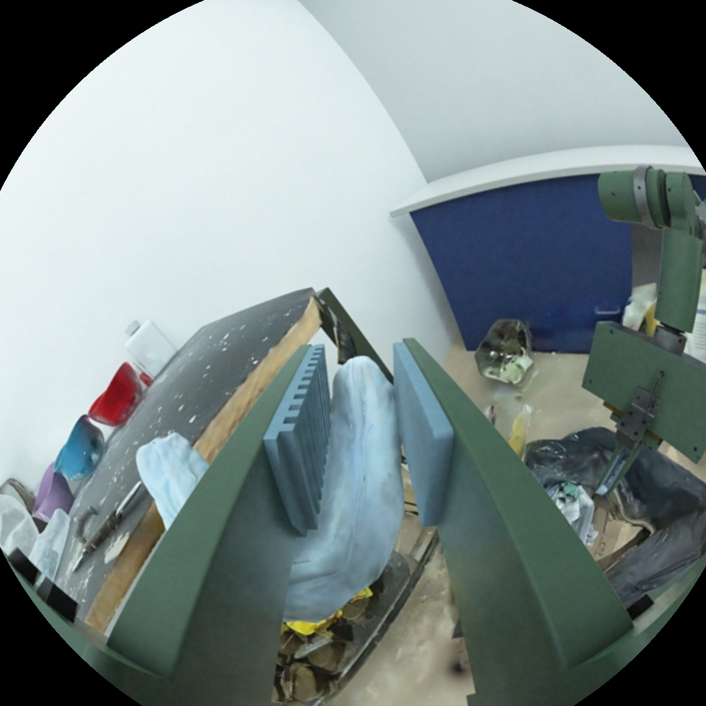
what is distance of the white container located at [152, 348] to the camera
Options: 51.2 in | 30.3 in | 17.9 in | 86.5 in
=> 17.9 in
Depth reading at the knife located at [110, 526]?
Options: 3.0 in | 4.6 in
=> 4.6 in
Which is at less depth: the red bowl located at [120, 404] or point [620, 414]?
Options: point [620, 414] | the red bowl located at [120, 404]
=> point [620, 414]
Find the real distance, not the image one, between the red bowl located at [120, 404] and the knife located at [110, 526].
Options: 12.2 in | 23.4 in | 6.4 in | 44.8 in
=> 12.2 in
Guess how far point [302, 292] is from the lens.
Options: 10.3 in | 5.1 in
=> 10.3 in
